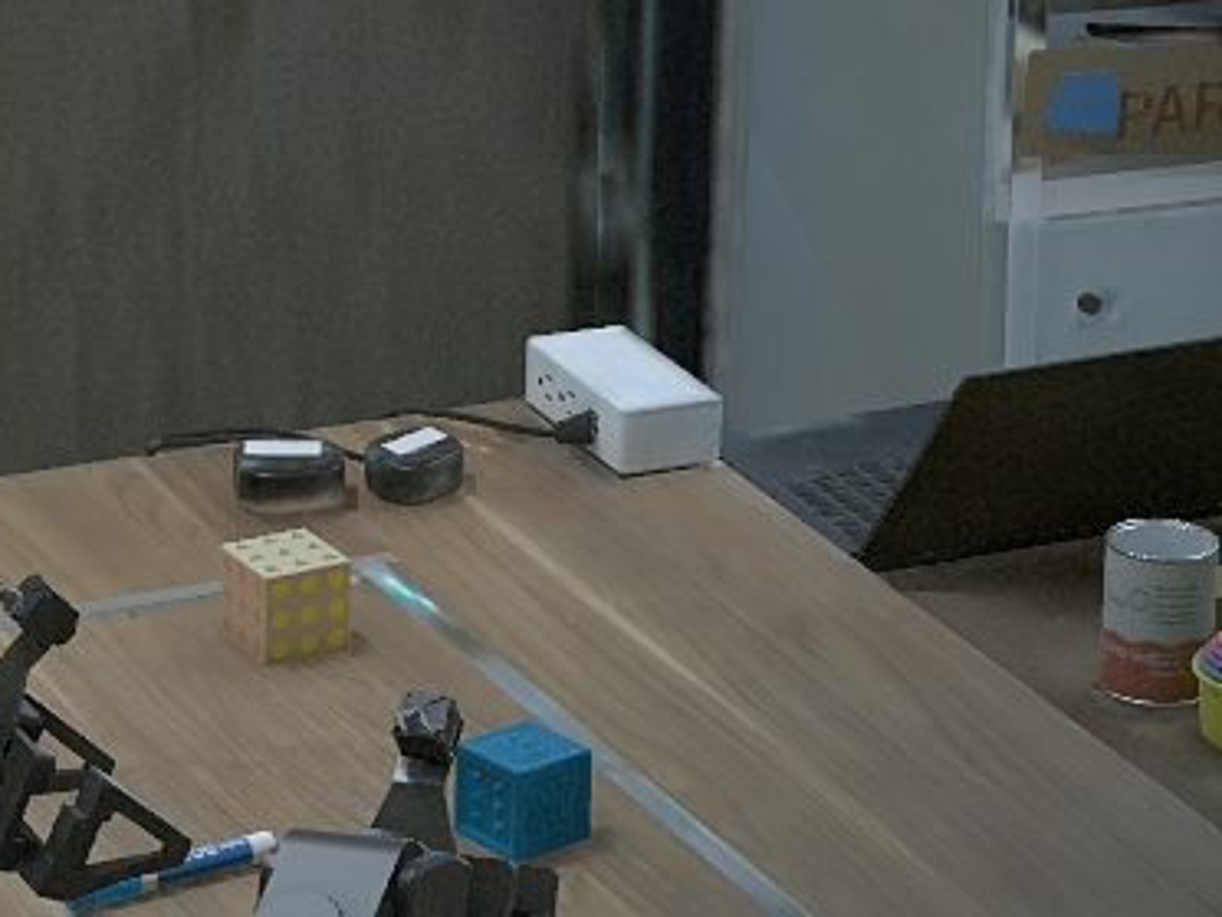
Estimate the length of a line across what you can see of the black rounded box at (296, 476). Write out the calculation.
True size ≈ 6.8 cm
Endpoints: (234, 476), (344, 476)
Size in the image = 344 - 234 = 110 px
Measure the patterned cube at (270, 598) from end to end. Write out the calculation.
True size ≈ 7.8 cm
Endpoints: (220, 598), (351, 598)
Size in the image = 351 - 220 = 131 px
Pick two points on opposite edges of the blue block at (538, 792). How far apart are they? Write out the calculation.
True size ≈ 7.5 cm
Endpoints: (453, 792), (590, 792)
Size in the image = 590 - 453 = 137 px
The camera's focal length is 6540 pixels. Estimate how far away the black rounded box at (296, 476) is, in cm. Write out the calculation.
Depth = focal length * true size / size in the image = 6540 * 6.8 / 110 = 404.3 cm
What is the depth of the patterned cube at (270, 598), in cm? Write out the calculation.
Depth = focal length * true size / size in the image = 6540 * 7.8 / 131 = 389.4 cm
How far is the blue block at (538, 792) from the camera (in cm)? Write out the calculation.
Depth = focal length * true size / size in the image = 6540 * 7.5 / 137 = 358.0 cm
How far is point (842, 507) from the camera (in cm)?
411.0
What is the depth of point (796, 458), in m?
4.19
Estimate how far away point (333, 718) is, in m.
3.72
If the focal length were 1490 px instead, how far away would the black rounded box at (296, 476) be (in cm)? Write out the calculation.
Depth = focal length * true size / size in the image = 1490 * 6.8 / 110 = 92.1 cm
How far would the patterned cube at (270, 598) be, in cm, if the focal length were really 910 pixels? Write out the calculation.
Depth = focal length * true size / size in the image = 910 * 7.8 / 131 = 54.2 cm
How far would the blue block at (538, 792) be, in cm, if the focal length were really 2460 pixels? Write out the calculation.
Depth = focal length * true size / size in the image = 2460 * 7.5 / 137 = 134.7 cm
